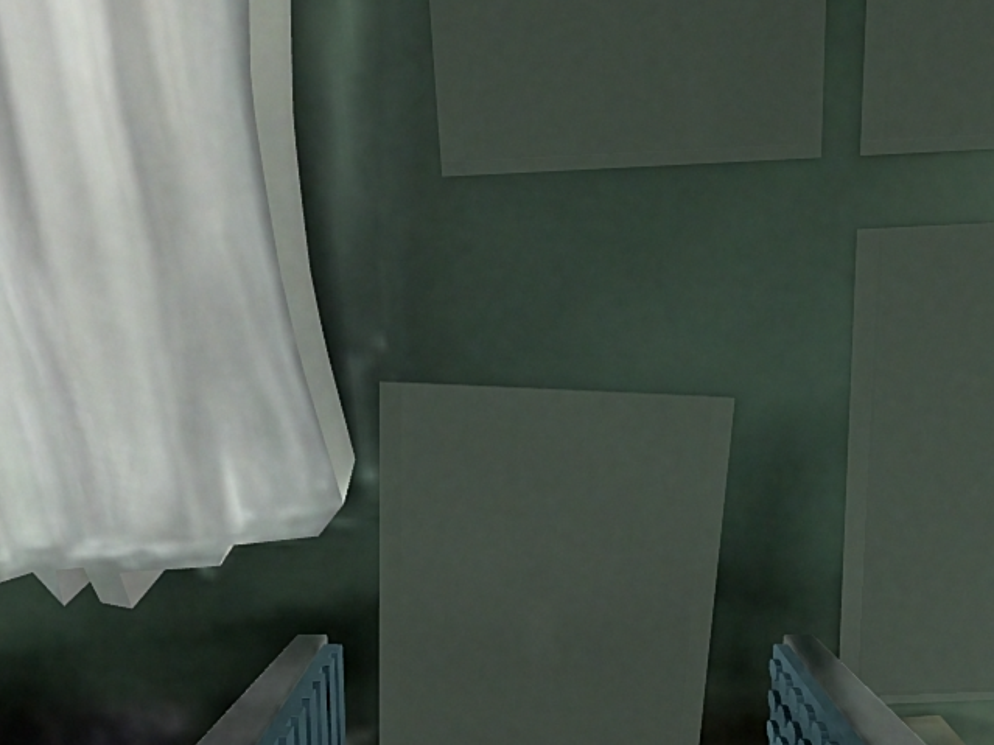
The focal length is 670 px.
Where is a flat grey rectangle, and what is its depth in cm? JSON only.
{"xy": [539, 551], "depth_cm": 12.4}
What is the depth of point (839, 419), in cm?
12.1
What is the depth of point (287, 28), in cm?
10.6
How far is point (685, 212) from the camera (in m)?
0.11
